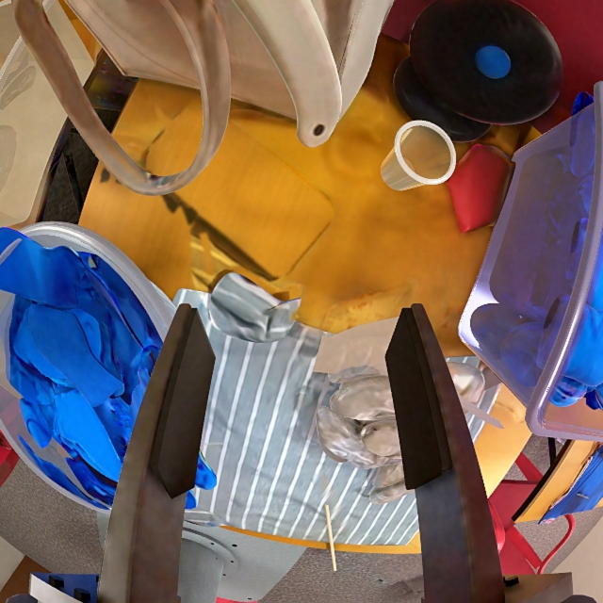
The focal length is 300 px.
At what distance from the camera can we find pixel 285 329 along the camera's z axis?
0.808ft

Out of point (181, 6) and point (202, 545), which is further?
point (202, 545)

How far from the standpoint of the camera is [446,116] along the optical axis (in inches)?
8.43

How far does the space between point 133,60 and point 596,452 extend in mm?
982

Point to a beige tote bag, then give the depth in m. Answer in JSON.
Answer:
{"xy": [303, 64], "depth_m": 0.063}

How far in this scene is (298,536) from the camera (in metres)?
0.299

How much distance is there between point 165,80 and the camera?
0.206m

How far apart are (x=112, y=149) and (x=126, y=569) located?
0.212 meters

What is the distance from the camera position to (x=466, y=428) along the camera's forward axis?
0.061 metres

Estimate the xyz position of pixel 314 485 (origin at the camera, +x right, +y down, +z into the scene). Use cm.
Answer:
(1.4, 20.0, 28.4)

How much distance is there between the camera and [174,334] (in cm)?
8.2

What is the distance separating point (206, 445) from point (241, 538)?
448 millimetres

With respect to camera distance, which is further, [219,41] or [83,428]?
[83,428]

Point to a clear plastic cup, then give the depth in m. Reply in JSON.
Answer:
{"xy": [428, 156], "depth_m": 0.214}

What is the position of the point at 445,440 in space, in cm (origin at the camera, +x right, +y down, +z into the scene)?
(3.4, 3.3, 6.1)

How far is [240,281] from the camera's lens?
9.40 inches

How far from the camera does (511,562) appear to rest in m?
0.558

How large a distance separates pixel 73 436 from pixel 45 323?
101 millimetres

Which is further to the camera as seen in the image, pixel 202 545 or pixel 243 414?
pixel 202 545
